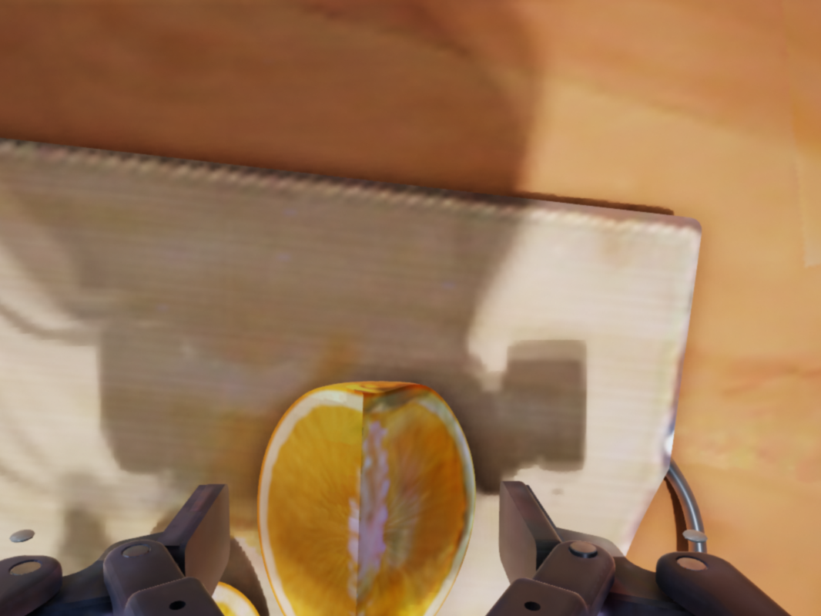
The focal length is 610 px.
what move, relative to the hand itself, reaches the spot at (487, 119)
In centimetres, please. Just the number. Use signs: + is right and down and forward. [+3.9, -11.4, +3.3]
Figure out whether the spot at (749, 449) lies left or right of the hand. right
depth of the spot at (749, 449)
In centimetres, please. Just the number. 20.6
